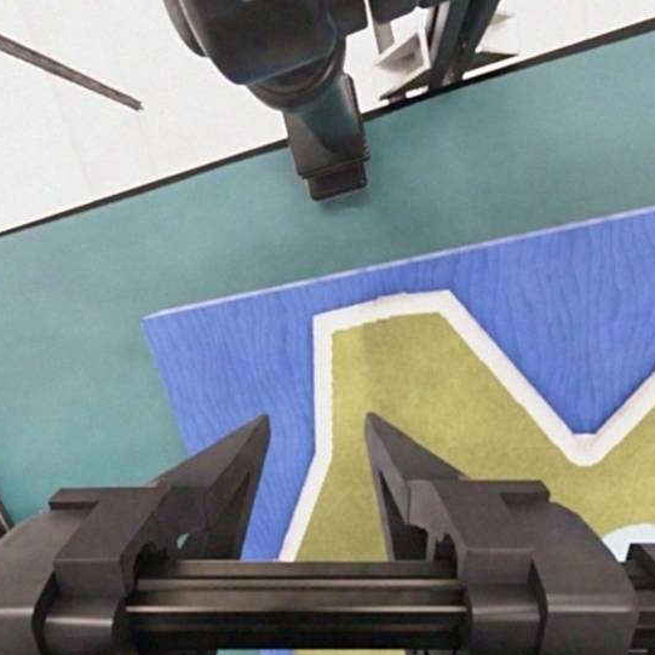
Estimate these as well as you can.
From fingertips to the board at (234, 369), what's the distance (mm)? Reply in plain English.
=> Something like 62 mm.
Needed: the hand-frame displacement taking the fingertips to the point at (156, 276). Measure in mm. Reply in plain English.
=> Estimate: 114 mm left, 46 mm up and 126 mm forward.
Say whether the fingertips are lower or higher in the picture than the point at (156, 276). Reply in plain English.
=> In the picture, the fingertips appear lower than the point at (156, 276).
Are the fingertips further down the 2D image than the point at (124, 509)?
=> No.
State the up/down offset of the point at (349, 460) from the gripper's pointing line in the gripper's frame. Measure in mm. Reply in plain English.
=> Around 32 mm down, I think.
